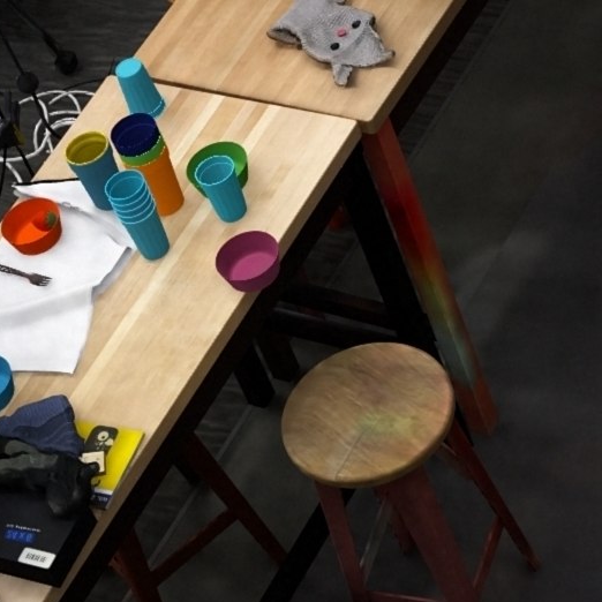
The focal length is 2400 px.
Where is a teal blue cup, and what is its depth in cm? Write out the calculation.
Position in the image: (223, 182)
Edges: (208, 158), (239, 220)
Size in the image = √((239 - 208)² + (220 - 158)²) = 69 px
Physical size ≈ 13.0 cm
Distance = focal length × physical size / size in the image = 2400 × 13.0 / 69 = 452.2 cm
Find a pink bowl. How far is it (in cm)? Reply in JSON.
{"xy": [257, 255], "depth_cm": 435.7}
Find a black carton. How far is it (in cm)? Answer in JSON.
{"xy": [45, 552], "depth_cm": 399.2}
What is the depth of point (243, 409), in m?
5.504
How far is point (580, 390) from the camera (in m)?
5.210
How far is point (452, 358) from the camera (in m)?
5.037
